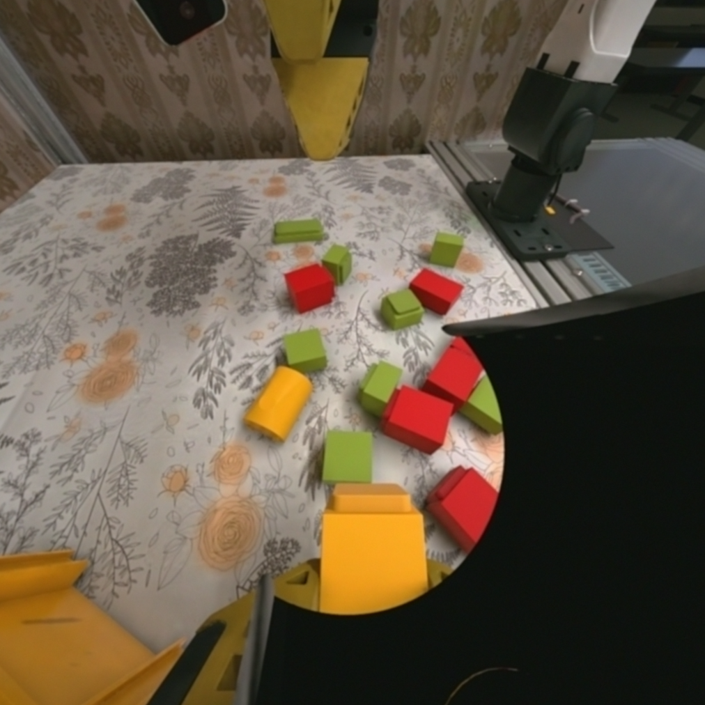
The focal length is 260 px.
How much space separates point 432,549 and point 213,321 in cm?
27.1

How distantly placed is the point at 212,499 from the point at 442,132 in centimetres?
74.2

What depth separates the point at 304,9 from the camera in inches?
3.49

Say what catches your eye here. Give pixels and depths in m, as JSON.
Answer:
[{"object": "green toy brick", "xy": [405, 305], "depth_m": 0.250}, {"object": "red toy brick", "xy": [407, 415], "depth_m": 0.180}]

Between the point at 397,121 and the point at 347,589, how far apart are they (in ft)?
2.339

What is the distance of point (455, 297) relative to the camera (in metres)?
0.260

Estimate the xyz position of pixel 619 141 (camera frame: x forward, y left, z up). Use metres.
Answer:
(0.594, -0.611, 0.483)

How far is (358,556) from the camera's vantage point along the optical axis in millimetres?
77

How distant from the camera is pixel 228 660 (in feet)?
0.169

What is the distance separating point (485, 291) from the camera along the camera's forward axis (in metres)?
0.299

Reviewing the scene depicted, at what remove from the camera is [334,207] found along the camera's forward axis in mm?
401

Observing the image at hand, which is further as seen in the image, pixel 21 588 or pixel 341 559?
pixel 21 588

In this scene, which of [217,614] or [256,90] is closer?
[217,614]

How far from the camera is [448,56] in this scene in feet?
1.515

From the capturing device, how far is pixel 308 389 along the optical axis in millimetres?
206

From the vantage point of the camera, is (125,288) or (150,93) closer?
(125,288)

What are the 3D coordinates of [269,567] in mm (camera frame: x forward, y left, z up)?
(157, 51, -131)

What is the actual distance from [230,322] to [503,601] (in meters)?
0.290
